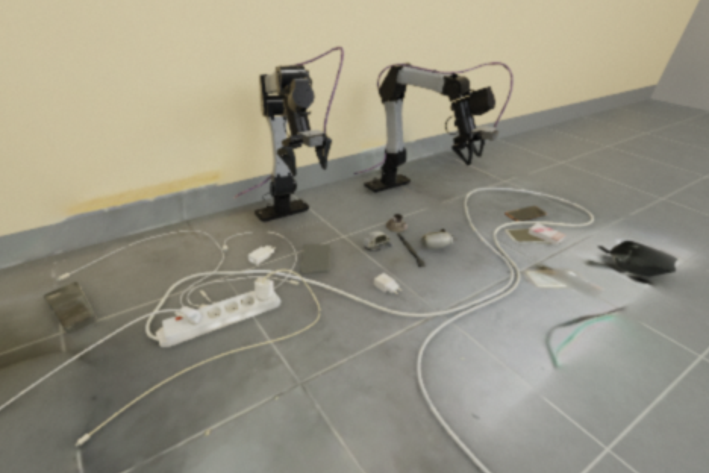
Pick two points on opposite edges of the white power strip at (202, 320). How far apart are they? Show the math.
Real span ≈ 31.5 cm
Opposite edges: (157, 336), (277, 296)
Span in the image = √((277 - 157)² + (336 - 296)²) = 126 px
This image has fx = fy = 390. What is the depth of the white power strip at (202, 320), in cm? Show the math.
Depth = focal length · real span / span in the image = 390 · 31.5 / 126 = 97.5 cm
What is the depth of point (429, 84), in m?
1.34
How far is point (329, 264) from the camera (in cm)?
122.7
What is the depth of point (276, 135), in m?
1.30
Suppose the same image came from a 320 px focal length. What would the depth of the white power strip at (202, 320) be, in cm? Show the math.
Depth = focal length · real span / span in the image = 320 · 31.5 / 126 = 80.0 cm
